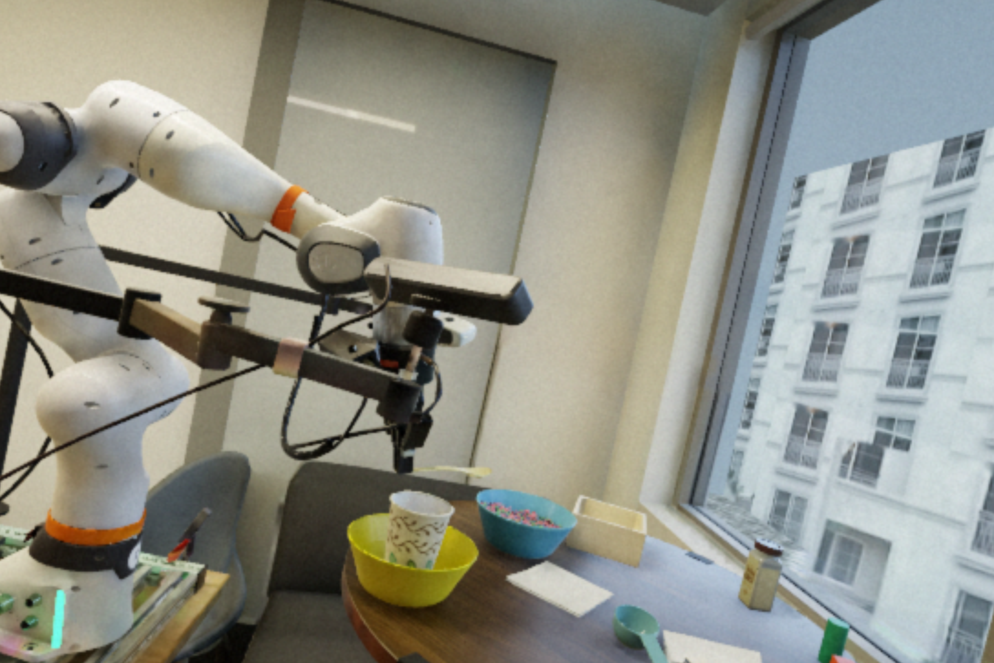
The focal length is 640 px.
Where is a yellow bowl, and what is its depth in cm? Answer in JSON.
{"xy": [428, 583], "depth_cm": 78.3}
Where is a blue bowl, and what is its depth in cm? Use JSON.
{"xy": [512, 536], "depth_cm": 102.3}
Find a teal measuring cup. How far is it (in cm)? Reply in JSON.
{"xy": [627, 618], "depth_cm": 87.0}
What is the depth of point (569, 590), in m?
0.956
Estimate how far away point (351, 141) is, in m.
2.422
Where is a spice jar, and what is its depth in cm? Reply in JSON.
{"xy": [764, 587], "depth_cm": 105.4}
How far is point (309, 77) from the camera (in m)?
2.378
